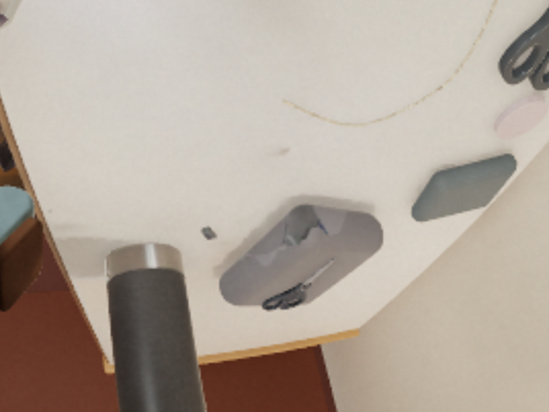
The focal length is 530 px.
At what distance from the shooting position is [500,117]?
51.5 centimetres

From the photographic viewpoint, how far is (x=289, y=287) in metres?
0.666

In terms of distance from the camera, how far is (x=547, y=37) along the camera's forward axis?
1.310 ft

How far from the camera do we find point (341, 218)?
582 mm

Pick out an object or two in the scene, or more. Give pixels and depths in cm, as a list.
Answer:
- thin whitish rod [3,15]: 13.5 cm
- dark grey thermos [169,339]: 53.9 cm
- grey pouch [324,238]: 56.0 cm
- flat grey-green case [486,175]: 58.7 cm

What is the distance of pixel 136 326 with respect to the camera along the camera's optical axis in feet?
1.765

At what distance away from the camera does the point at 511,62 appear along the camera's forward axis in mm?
418

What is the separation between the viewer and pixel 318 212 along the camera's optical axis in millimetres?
563

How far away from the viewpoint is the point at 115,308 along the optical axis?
0.558 m

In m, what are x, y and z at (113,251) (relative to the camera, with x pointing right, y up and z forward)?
(-0.182, -0.055, 0.584)
